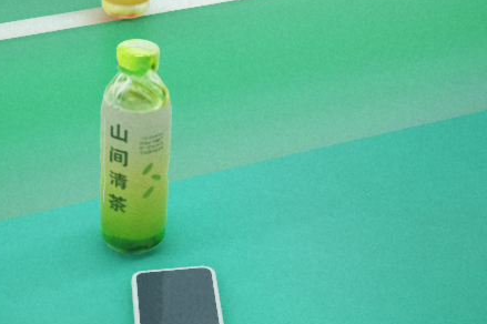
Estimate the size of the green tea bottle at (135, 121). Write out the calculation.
Physical size ≈ 20.6 cm
Edges: (131, 253), (139, 38)
Apparent size = sqrt((139 - 131)^2 + (253 - 38)^2) = 215 px
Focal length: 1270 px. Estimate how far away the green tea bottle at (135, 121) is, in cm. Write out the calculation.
Distance from the camera = focal length * physical size / apparent size = 1270 * 20.6 / 215 = 121.7 cm
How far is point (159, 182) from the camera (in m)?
1.162
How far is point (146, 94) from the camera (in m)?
1.118
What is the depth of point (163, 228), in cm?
119.5
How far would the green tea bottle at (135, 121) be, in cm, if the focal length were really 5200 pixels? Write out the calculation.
Distance from the camera = focal length * physical size / apparent size = 5200 * 20.6 / 215 = 498.2 cm
